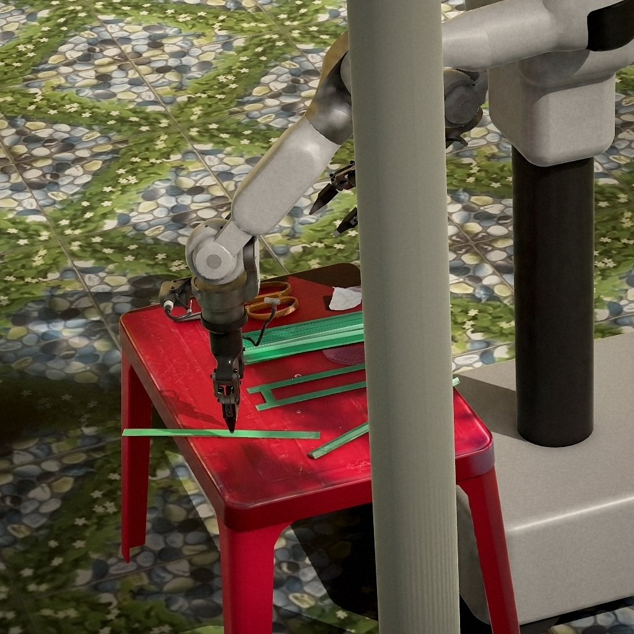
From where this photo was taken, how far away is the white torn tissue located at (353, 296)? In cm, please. 407 centimeters.
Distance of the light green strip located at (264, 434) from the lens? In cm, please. 374 centimeters.
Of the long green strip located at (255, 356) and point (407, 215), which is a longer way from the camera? The long green strip located at (255, 356).
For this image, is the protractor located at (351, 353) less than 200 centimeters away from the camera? Nope.
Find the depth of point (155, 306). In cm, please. 409 centimeters.
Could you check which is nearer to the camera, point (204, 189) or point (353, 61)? Point (353, 61).
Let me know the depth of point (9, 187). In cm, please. 554 centimeters.
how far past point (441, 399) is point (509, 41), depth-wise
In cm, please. 103 centimeters.
